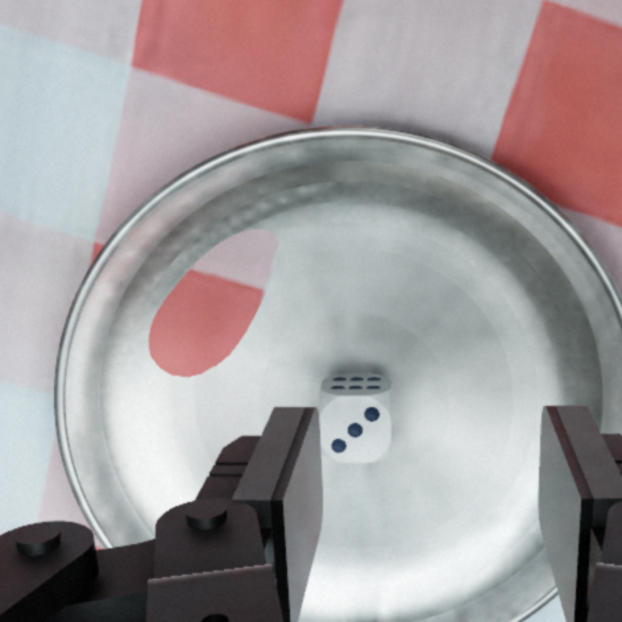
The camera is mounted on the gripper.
Q1. From the fingertips, how far forward (along the gripper axis) is the small white die?
A1. About 6.4 cm along the axis.

Q2. How far off is the spot at x=395, y=82 from the fingertips in each gripper direction?
A2. Looks like 0.7 cm to the left, 5.7 cm up and 8.3 cm forward.

Q3. What's the approach distance from the fingertips to the spot at x=92, y=260?
A3. It's 7.9 cm.

